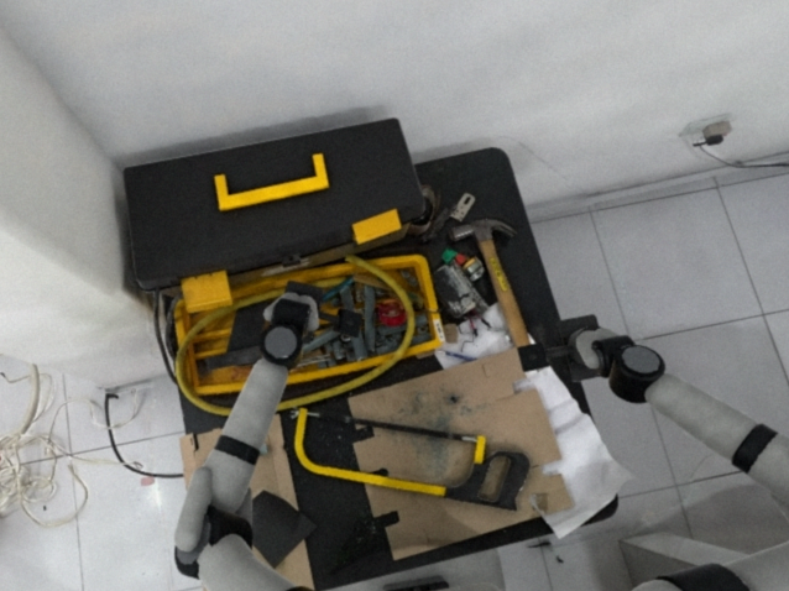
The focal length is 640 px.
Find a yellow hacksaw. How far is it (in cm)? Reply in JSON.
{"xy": [480, 464], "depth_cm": 118.6}
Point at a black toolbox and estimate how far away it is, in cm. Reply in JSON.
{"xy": [197, 246], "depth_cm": 106.4}
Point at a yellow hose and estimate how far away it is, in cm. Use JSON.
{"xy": [393, 356], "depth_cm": 120.2}
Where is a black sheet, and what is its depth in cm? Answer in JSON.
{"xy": [275, 519], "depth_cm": 118.3}
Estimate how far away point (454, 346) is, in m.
1.26
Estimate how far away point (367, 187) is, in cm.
108.9
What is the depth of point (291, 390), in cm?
124.5
